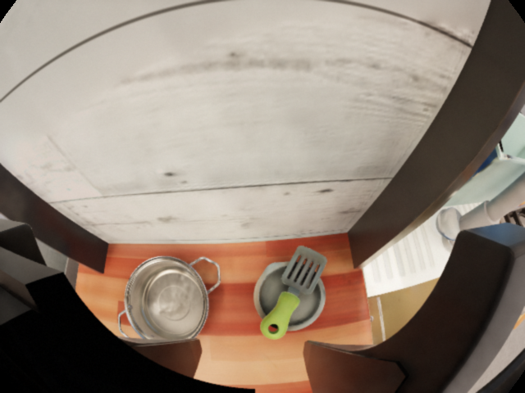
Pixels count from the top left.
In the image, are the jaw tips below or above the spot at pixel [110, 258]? below
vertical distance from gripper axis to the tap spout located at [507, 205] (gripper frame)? up: 72 mm
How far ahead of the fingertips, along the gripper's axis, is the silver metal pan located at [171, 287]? 112 mm
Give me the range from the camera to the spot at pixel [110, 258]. 236 mm
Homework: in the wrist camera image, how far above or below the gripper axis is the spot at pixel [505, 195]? up: 83 mm
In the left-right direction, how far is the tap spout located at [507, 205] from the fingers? right: 277 mm
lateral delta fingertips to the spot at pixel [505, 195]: right: 275 mm
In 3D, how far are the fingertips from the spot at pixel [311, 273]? 105 mm
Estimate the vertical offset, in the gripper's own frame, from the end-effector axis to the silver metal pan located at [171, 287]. down: 36 mm
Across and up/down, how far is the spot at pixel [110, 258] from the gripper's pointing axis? left: 200 mm, down: 17 mm
